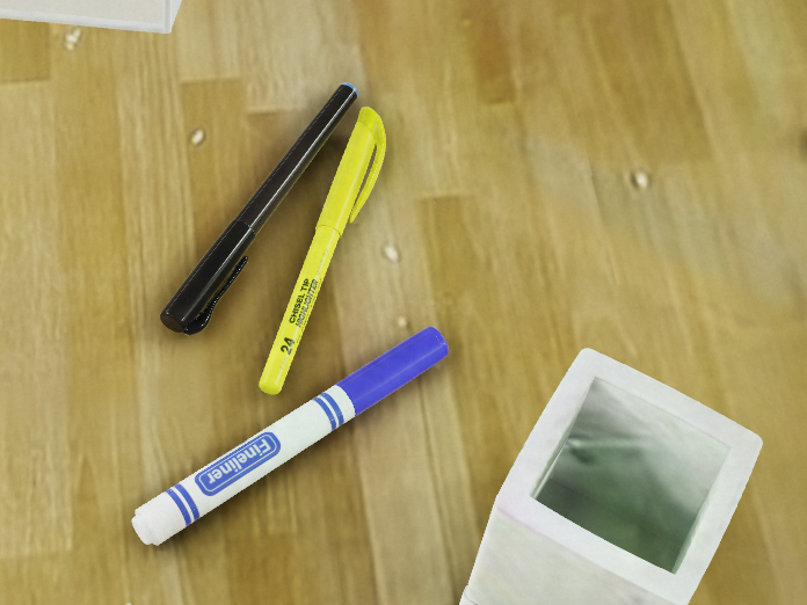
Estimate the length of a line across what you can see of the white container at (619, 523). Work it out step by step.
Physical size ≈ 6.8 cm
Opposite edges: (511, 469), (707, 567)
Apparent size = √((707 - 511)² + (567 - 469)²) = 219 px
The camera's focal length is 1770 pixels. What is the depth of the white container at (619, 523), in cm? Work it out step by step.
Distance from the camera = focal length × physical size / apparent size = 1770 × 6.8 / 219 = 55.0 cm
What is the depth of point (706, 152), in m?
0.764
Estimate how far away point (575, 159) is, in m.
0.756
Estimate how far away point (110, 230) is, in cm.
71.6
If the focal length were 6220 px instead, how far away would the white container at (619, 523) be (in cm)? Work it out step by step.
Distance from the camera = focal length × physical size / apparent size = 6220 × 6.8 / 219 = 193.1 cm
